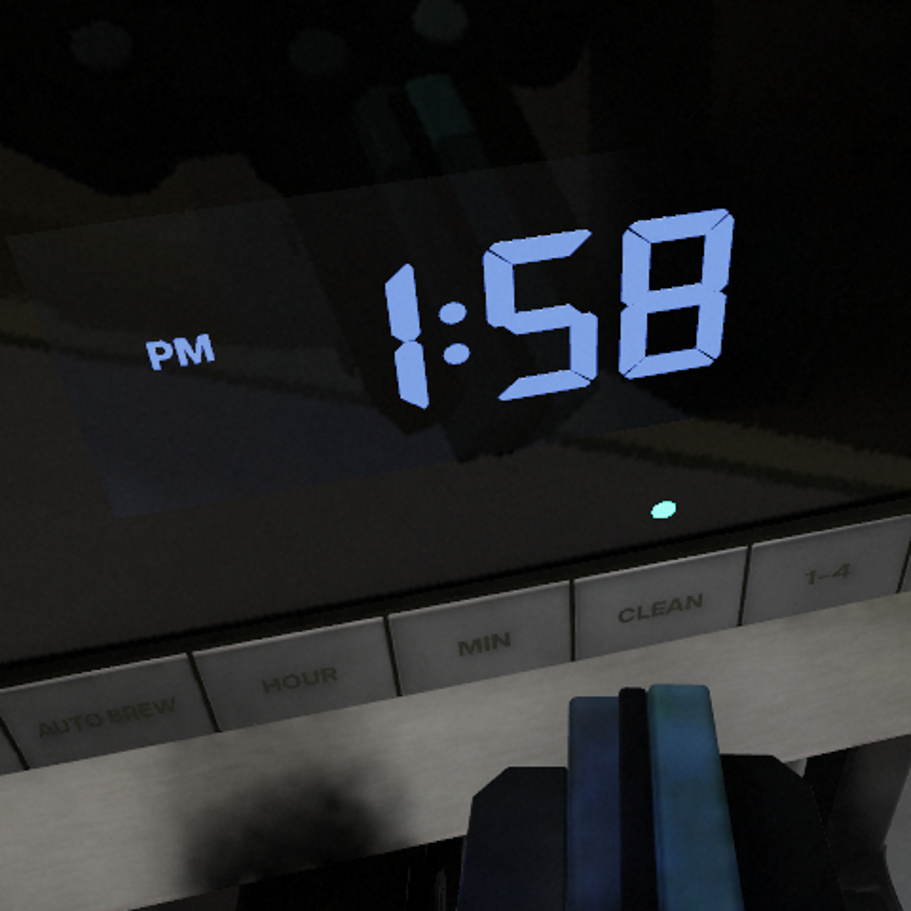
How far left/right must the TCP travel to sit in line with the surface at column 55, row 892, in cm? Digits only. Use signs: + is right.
-5.7
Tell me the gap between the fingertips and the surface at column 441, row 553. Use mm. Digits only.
25
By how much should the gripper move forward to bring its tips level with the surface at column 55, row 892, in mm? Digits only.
23
